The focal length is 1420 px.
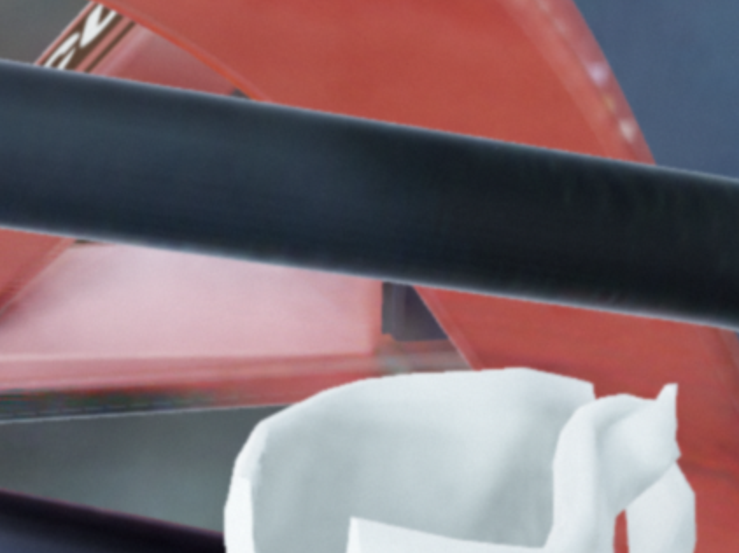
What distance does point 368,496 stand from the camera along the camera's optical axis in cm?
8.3

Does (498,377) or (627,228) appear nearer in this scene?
(498,377)

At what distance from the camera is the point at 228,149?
0.964ft

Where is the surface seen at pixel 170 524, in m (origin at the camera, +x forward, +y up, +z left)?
(0.281, -0.048, 0.039)

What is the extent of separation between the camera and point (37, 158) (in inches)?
11.26

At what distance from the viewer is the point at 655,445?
0.222 feet

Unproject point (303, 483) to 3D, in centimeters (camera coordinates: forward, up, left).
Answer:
(7.9, -1.1, 0.4)

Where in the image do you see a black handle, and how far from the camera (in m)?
[344, 184], 0.298 m

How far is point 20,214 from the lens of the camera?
0.293 metres

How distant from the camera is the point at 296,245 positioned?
0.302 metres

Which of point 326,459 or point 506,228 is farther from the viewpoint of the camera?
point 506,228

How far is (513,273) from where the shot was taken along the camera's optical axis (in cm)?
31.1

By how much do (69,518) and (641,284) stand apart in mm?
133

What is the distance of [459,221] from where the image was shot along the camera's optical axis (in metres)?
0.303

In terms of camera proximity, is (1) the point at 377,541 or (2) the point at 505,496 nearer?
(1) the point at 377,541

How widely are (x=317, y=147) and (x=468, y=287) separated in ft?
0.156

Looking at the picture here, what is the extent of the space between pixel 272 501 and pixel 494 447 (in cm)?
1.7
